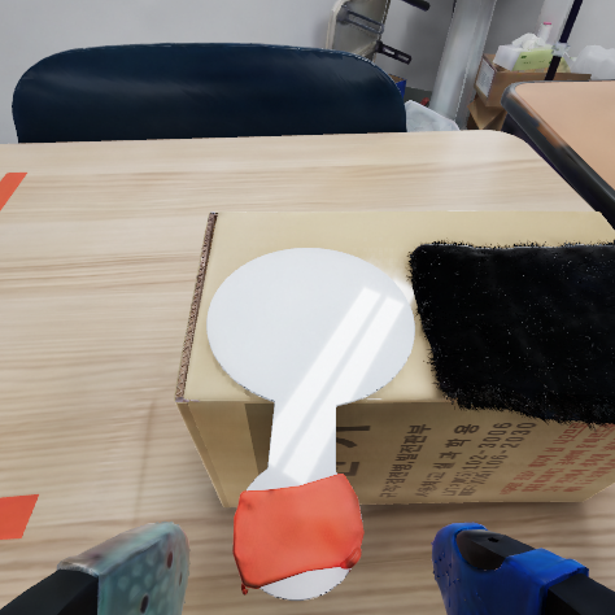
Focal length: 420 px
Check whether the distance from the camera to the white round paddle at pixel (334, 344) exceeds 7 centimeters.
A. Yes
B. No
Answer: A
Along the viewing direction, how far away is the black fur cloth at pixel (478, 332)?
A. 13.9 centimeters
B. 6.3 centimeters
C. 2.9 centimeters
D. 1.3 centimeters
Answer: A
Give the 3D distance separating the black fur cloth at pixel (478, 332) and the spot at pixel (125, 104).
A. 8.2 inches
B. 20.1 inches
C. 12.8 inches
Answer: B
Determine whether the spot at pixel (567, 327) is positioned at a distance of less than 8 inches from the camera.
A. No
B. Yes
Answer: B
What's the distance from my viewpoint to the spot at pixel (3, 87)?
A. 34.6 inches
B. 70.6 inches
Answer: A
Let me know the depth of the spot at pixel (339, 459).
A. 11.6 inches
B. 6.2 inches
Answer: B
